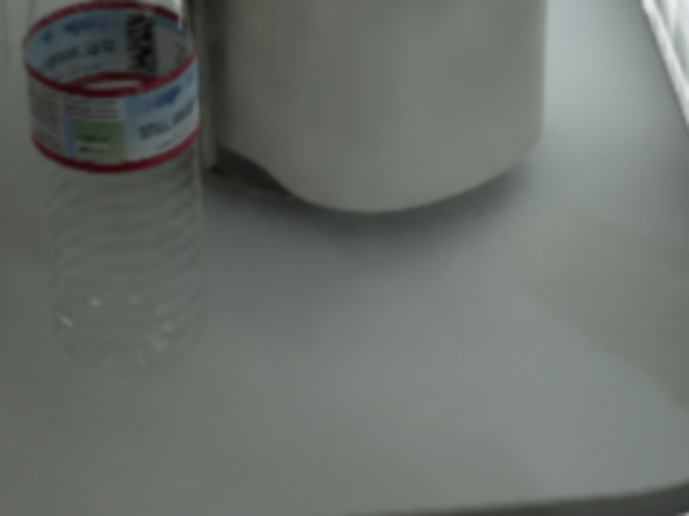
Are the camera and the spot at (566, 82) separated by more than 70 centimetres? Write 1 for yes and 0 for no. 1
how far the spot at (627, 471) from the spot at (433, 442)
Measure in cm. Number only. 7.5
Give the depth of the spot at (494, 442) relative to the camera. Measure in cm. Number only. 100.3
